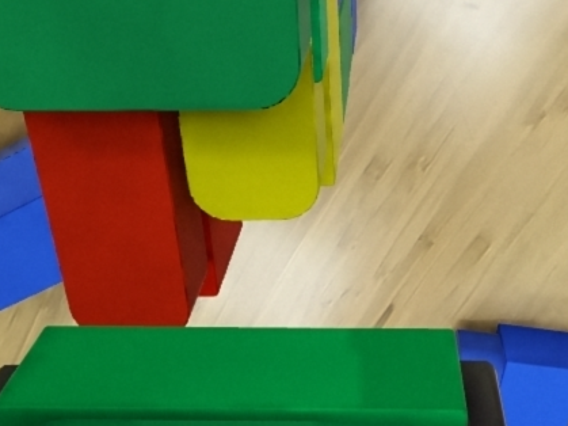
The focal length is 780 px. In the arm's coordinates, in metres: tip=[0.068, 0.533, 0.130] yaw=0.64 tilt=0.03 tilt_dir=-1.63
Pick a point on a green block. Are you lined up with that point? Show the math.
Green block: pixel (231, 18)
Going straight down, the gripper lands at: (335, 45)
Offset right in the picture ≈ -0.004 m
Offset up in the picture ≈ 0.057 m
Picture right, in the arm's axes = (cos(yaw), sin(yaw)) = (cos(0.64), sin(0.64)) = (0.802, 0.597)
Picture up, in the arm's axes = (-sin(yaw), cos(yaw)) = (-0.597, 0.802)
Move = offset right × picture right + offset up × picture up = -0.004 × (0.802, 0.597) + 0.057 × (-0.597, 0.802) = (-0.037, 0.043) m
New position = tip + move = (0.068, 0.533) + (-0.037, 0.043) = (0.031, 0.576) m
Distance to move = √((-0.037)² + 0.043²) = 0.057 m
Lined up (within 0.02 m)? 0.057 ≥ 0.02, so no
